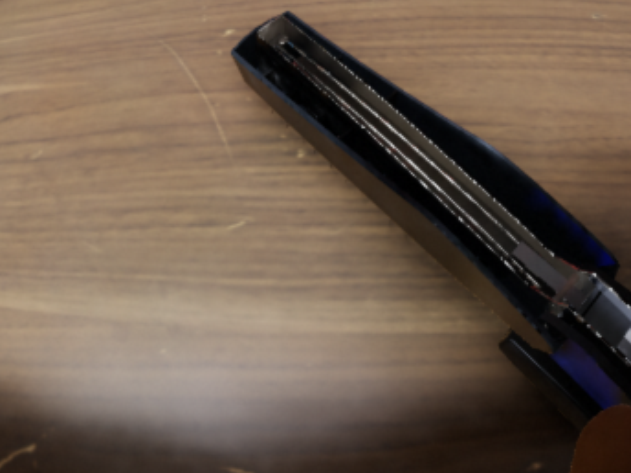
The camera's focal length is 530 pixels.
Nearer to camera: the black stapler near [369, 114], or the spot at [626, 453]?
the spot at [626, 453]

What's the z-distance of the spot at [254, 103] from the camera? Roughly is fine.
21cm

What depth does the camera see the spot at [79, 72] at? Roughly is fine.
22cm

Which one's nearer, the spot at [15, 176] or the spot at [342, 296]?
the spot at [342, 296]

How far off is the spot at [191, 195] from whoever took this picture? Roughly is fine.
19cm

Need depth of the spot at [118, 50] from the camera. Roughly is fine.
23cm

Calculate the distance from the black stapler near [369, 114] to the spot at [118, 50]. Roughly is fine.
13cm

What is the true 3D distance from the spot at [342, 296] to the spot at [79, 72]? Roughly is fine.
16cm

